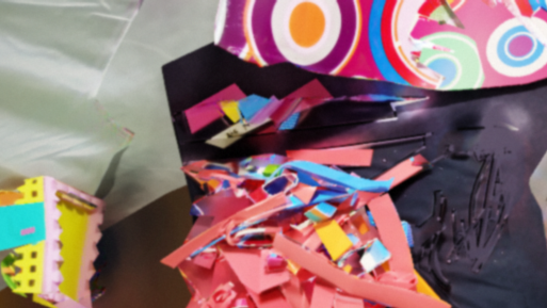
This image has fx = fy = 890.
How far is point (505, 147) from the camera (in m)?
0.985
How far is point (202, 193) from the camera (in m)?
1.130
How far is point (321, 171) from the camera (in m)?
1.025
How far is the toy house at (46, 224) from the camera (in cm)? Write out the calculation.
True size ≈ 18.8 cm
Opposite edges: (16, 292), (65, 183)
Size in the image = √((65 − 16)² + (292 − 183)²) = 120 px
Depth = focal length × true size / size in the image = 890 × 18.8 / 120 = 139.4 cm
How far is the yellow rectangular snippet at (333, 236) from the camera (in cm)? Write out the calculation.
True size ≈ 4.3 cm
Opposite edges: (324, 221), (344, 253)
Size in the image = √((344 − 324)² + (253 − 221)²) = 38 px
Depth = focal length × true size / size in the image = 890 × 4.3 / 38 = 100.7 cm
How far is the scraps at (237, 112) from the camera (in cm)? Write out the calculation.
True size ≈ 19.1 cm
Opposite edges: (189, 126), (325, 89)
Size in the image = √((325 − 189)² + (126 − 89)²) = 141 px
Depth = focal length × true size / size in the image = 890 × 19.1 / 141 = 120.6 cm
